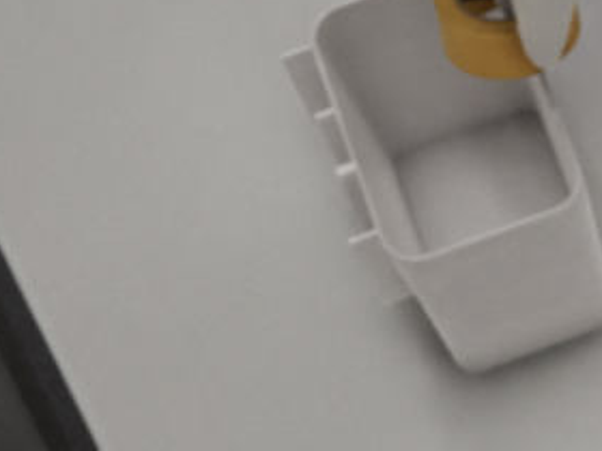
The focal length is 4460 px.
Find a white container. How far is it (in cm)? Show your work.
Pixel: (420, 153)
Endpoints: (353, 208), (565, 129)
Size in the image = √((565 − 353)² + (208 − 129)²) = 226 px
Physical size ≈ 7.0 cm
Depth = focal length × physical size ÷ size in the image = 4460 × 7.0 ÷ 226 = 138.1 cm
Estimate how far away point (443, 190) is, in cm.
144.7
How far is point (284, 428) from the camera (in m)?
1.42
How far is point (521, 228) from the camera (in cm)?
132.8
